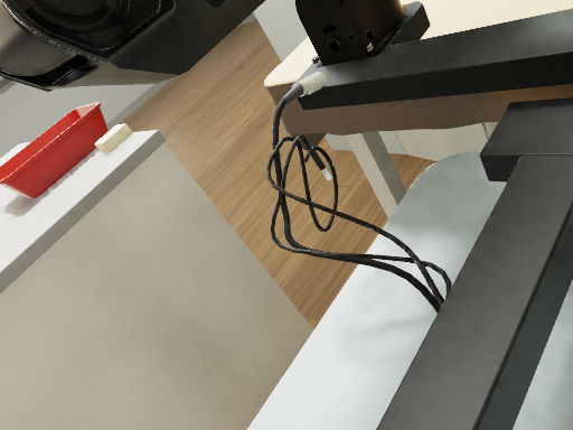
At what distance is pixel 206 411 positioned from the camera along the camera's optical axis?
0.979 meters

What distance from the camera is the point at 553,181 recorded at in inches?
10.02

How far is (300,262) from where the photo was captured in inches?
61.28

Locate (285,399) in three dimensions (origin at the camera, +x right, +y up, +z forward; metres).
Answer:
(0.000, -0.154, 0.376)

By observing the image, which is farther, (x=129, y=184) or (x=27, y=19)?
(x=129, y=184)

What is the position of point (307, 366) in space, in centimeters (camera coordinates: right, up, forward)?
(1.8, -13.1, 39.0)

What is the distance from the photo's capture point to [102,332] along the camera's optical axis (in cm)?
81.2

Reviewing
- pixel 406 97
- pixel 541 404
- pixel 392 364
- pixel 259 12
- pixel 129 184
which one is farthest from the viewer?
pixel 259 12

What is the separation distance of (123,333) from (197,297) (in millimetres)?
161

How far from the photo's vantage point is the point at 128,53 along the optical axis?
24.5 cm

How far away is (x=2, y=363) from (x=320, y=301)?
860 mm

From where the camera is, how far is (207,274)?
3.105 ft

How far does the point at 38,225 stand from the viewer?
773mm

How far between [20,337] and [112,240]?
0.208 m

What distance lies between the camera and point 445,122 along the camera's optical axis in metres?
0.518

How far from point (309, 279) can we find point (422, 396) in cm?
126.9

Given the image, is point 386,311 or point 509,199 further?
point 386,311
